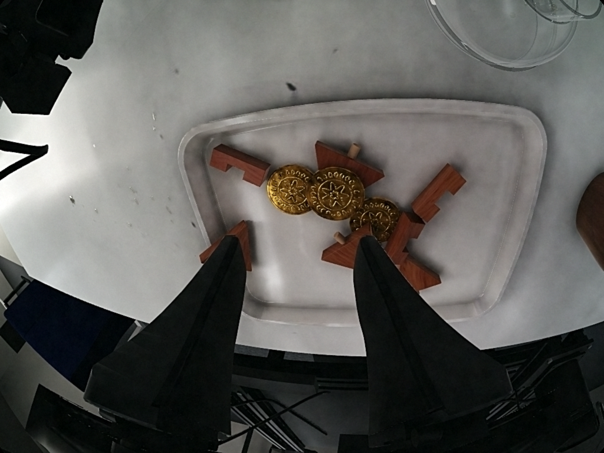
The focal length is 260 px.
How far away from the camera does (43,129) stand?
0.17 metres

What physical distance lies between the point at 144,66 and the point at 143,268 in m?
0.21

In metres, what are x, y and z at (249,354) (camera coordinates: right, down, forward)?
(-0.393, 0.961, 1.753)

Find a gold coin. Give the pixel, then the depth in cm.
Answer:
(337,203), 15.2 cm

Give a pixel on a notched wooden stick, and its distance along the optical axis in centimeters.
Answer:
(424,203), 14.0 centimeters

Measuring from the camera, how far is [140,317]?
0.32m

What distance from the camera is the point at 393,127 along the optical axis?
5.22 inches

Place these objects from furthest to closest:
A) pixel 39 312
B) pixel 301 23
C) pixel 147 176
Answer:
pixel 39 312 → pixel 147 176 → pixel 301 23

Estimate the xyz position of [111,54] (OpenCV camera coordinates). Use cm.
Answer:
(-14.7, -13.2, 12.8)

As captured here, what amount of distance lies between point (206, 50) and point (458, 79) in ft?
0.49

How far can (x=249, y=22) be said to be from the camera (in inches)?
4.48

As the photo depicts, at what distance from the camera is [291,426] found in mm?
561

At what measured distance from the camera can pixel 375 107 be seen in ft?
0.38

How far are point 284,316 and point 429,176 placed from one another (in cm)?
16.4

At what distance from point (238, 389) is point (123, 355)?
388 millimetres

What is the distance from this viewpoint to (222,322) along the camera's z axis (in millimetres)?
73

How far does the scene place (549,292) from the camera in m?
0.17

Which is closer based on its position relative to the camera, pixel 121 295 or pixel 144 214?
pixel 144 214

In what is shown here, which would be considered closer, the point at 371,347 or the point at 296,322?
the point at 371,347

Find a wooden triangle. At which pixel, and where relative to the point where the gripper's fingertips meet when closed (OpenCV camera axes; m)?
[359, 167], offset (0.033, -0.044, 0.040)
